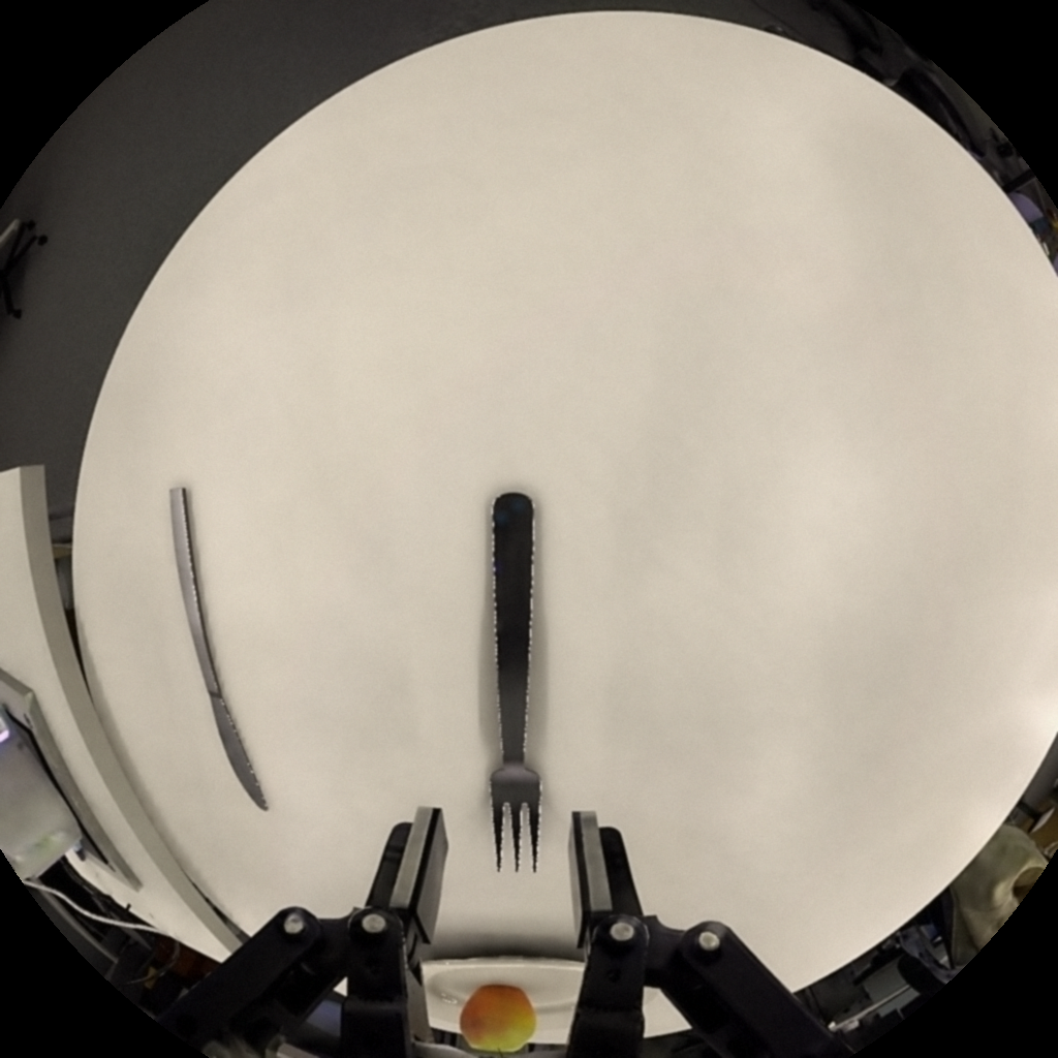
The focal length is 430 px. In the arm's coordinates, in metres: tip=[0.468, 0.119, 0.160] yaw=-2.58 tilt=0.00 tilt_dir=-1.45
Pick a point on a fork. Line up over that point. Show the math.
Fork: at (514, 539)
Going straight down, the gripper lands at: (512, 716)
Offset right in the image ≈ 0.001 m
Offset up in the image ≈ 0.075 m
Image right, in the arm's axes = (cos(yaw), sin(yaw)) = (cos(-2.58), sin(-2.58)) = (-0.846, -0.533)
Image up, in the arm's axes = (-sin(yaw), cos(yaw)) = (0.533, -0.846)
Move = offset right × image right + offset up × image up = 0.001 × (-0.846, -0.533) + 0.075 × (0.533, -0.846) = (0.039, -0.064) m
Target = tip + move = (0.468, 0.119) + (0.039, -0.064) = (0.507, 0.055) m
Length of the move = √(0.039² + (-0.064)²) = 0.075 m
Lined up before moving (within 0.02 m)? 0.075 ≥ 0.02, so no
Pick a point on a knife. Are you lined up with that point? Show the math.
Knife: at (246, 769)
Going straight down, the gripper lands at: (512, 716)
Offset right in the image ≈ -0.162 m
Offset up in the image ≈ -0.067 m
Image right, in the arm's axes = (cos(yaw), sin(yaw)) = (cos(-2.58), sin(-2.58)) = (-0.846, -0.533)
Image up, in the arm's axes = (-sin(yaw), cos(yaw)) = (0.533, -0.846)
Move = offset right × image right + offset up × image up = -0.162 × (-0.846, -0.533) + (-0.067) × (0.533, -0.846) = (0.101, 0.143) m
Target = tip + move = (0.468, 0.119) + (0.101, 0.143) = (0.569, 0.262) m
Length of the move = √(0.101² + 0.143²) = 0.175 m
Lined up (within 0.02 m)? 0.175 ≥ 0.02, so no
